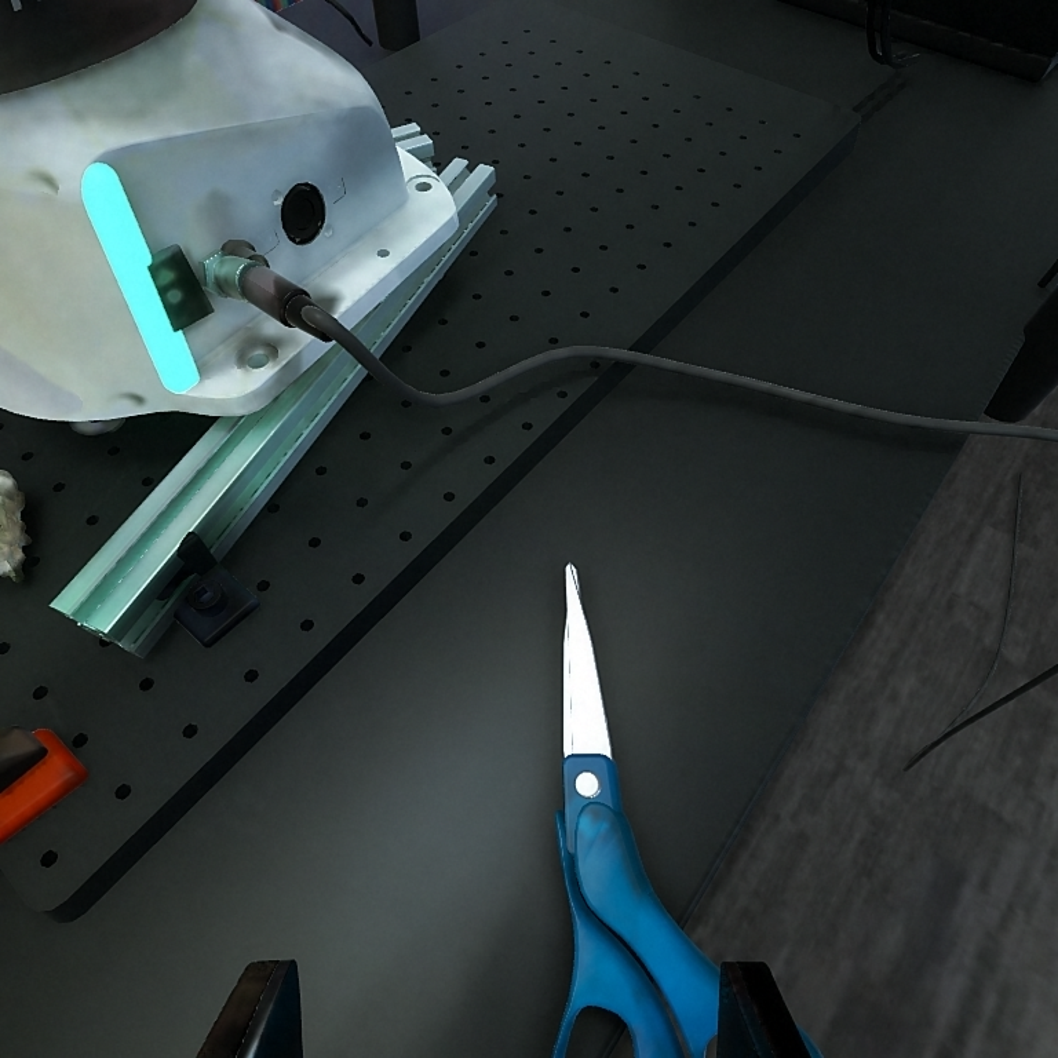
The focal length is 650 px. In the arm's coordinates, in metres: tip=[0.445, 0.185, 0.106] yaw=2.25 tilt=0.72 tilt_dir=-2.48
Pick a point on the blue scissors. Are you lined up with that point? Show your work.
Blue scissors: pixel (616, 894)
Going straight down, the gripper lands at: (514, 961)
Gap right in the image ≈ 0.031 m
Gap up in the image ≈ 0.018 m
Image right, in the arm's axes = (cos(yaw), sin(yaw)) = (cos(2.25), sin(2.25)) = (-0.628, 0.778)
Image up, in the arm's axes = (-sin(yaw), cos(yaw)) = (-0.778, -0.628)
Move = gap right * image right + gap up * image up = 0.031 * (-0.628, 0.778) + 0.018 * (-0.778, -0.628) = (-0.033, 0.013) m
Goal = tip + move = (0.445, 0.185) + (-0.033, 0.013) = (0.412, 0.198) m
Length of the move = sqrt((-0.033)^2 + 0.013^2) = 0.035 m
Lined up (within 0.02 m)? 0.035 >= 0.02, so no
